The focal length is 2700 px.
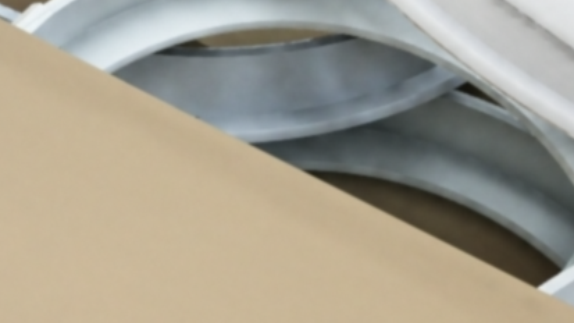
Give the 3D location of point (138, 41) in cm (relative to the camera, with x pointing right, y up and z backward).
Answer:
(-1.4, 1.1, -25.5)

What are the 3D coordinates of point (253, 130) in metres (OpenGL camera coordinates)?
(-0.003, 0.003, -0.266)

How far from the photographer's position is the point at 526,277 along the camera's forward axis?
0.274m

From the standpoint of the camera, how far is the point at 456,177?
27.8 centimetres

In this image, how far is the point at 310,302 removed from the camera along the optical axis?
0.128m

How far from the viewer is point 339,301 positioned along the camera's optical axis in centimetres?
12.9

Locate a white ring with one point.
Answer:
(548, 41)

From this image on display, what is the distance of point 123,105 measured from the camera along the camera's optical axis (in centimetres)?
13.9

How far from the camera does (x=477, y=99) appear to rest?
0.274 m

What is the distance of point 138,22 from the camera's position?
25.6 cm

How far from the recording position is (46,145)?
0.437ft
